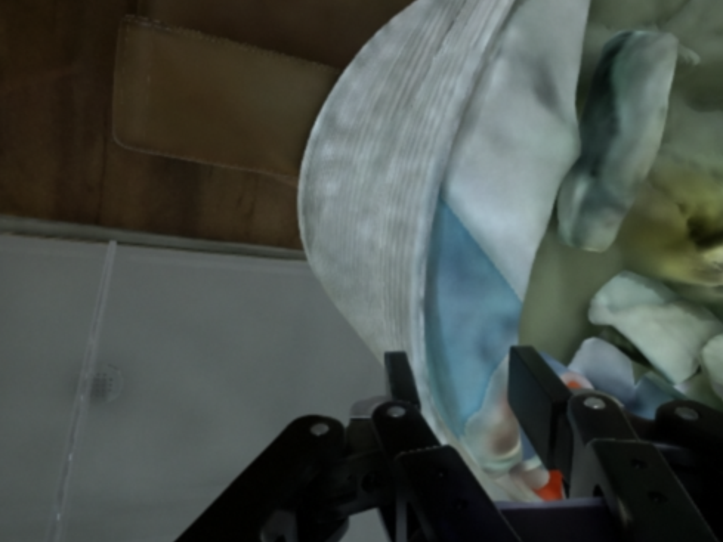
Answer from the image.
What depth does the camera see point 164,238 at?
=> 113.1 centimetres
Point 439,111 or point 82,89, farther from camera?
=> Point 82,89
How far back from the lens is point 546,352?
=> 25.4 centimetres
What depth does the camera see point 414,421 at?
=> 11.6 centimetres
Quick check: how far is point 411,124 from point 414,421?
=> 15.2 centimetres
